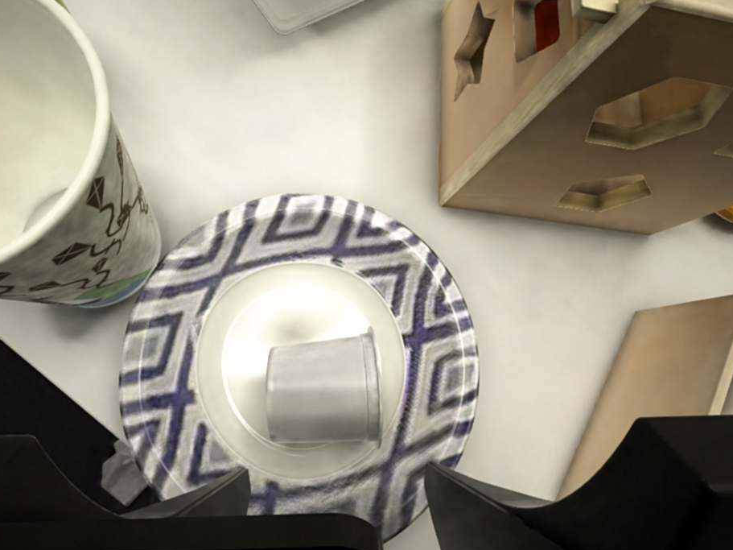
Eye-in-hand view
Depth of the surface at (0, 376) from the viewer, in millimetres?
748 mm
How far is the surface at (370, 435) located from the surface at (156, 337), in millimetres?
95 mm
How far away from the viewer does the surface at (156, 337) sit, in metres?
0.16 m
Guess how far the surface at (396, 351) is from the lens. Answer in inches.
8 in
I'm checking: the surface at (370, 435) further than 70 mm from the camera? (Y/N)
Y
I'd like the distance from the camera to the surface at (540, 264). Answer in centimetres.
25 cm
